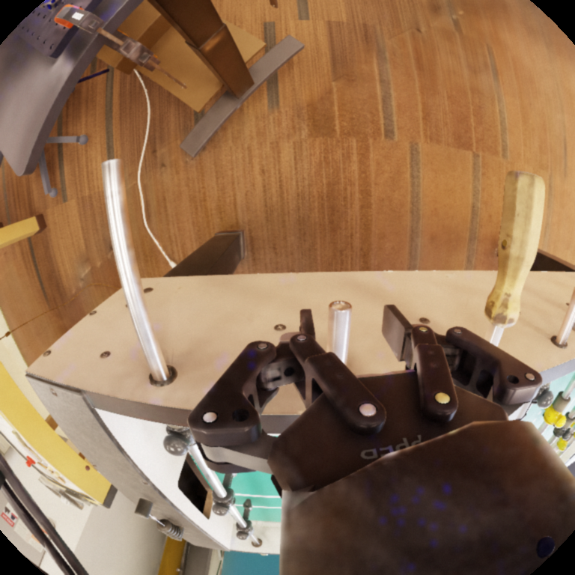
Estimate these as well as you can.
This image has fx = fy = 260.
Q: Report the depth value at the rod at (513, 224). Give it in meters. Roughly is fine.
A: 0.14 m
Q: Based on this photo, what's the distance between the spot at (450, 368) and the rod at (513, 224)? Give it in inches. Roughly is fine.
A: 5 in
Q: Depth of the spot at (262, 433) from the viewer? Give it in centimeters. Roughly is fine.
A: 8 cm
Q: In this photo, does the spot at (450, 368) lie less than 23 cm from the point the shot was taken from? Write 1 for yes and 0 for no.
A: 1
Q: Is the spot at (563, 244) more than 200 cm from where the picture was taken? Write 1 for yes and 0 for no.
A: 0
